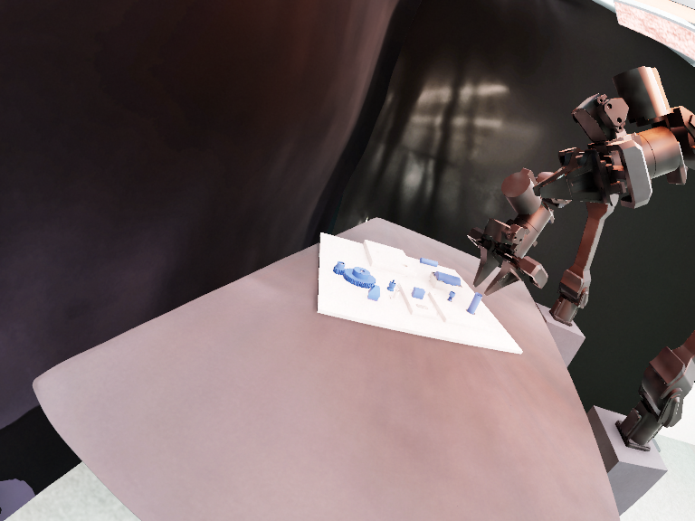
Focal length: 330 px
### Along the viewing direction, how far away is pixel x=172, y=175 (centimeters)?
74.0 centimetres, roughly.

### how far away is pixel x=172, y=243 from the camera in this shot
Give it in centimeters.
The camera is 88.7 centimetres from pixel x=172, y=243.

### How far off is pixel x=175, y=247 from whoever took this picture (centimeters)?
About 90.6 centimetres from the camera.

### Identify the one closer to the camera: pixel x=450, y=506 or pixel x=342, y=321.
The nearer one is pixel x=450, y=506.

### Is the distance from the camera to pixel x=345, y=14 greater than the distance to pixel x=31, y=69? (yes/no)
yes

